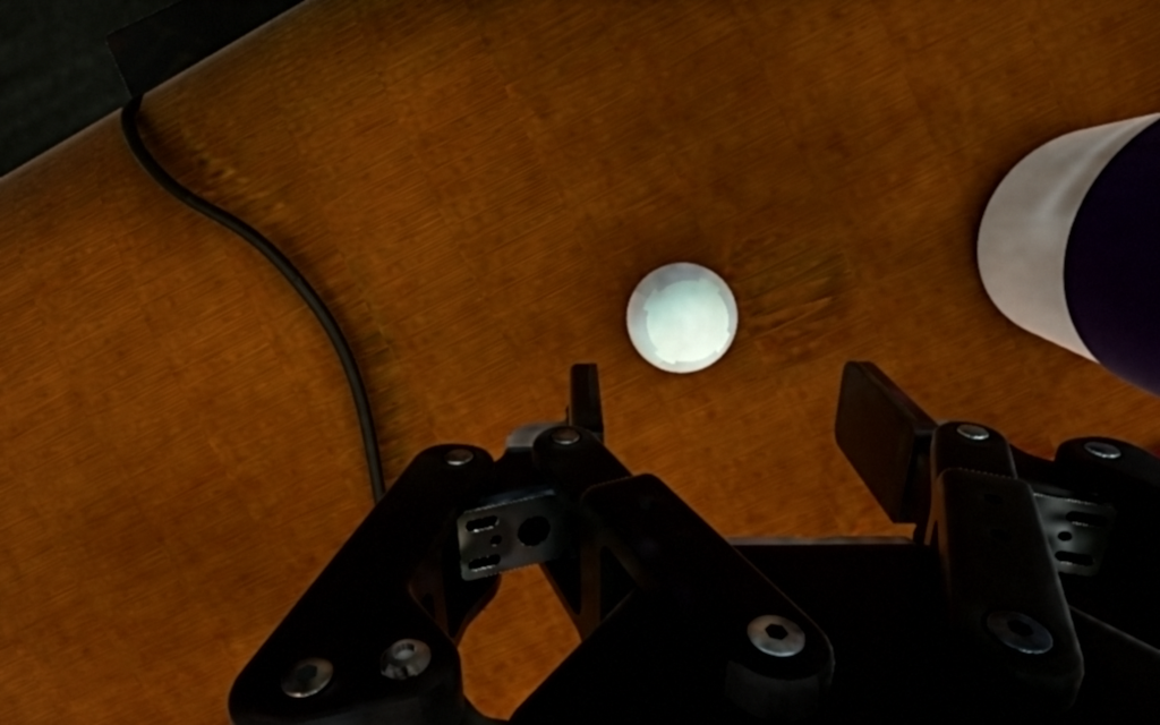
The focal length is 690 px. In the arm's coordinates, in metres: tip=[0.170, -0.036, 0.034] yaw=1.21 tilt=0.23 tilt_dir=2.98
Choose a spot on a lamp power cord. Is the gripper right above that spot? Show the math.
Lamp power cord: at (335, 334)
Where the gripper would land: (694, 360)
Gap right in the picture: about -0.129 m
Gap up in the picture: about 0.005 m
Picture right, in the arm's axes = (cos(yaw), sin(yaw)) = (cos(1.21), sin(1.21)) = (0.353, 0.936)
Picture up, in the arm's axes = (-sin(yaw), cos(yaw)) = (-0.936, 0.353)
Move = gap right * picture right + gap up * picture up = -0.129 * (0.353, 0.936) + 0.005 * (-0.936, 0.353) = (-0.050, -0.119) m
Goal = tip + move = (0.170, -0.036) + (-0.050, -0.119) = (0.120, -0.155) m
Distance to move = sqrt((-0.050)^2 + (-0.119)^2) = 0.129 m
Lined up (within 0.02 m)? 0.129 >= 0.02, so no
